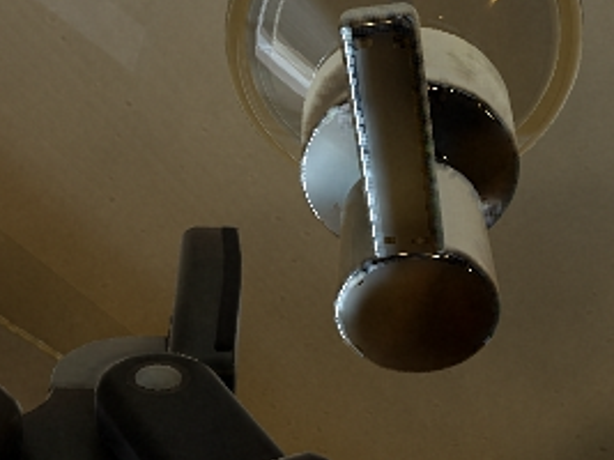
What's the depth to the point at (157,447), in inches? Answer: 4.3 inches, roughly.
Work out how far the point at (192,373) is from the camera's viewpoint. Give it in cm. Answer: 12.0 centimetres.
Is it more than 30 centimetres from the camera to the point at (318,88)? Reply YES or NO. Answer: NO
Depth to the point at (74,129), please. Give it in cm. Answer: 39.4 centimetres from the camera.
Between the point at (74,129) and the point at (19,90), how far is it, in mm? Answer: Just about 21 millimetres.
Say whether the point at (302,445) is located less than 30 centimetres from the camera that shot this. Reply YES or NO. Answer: NO
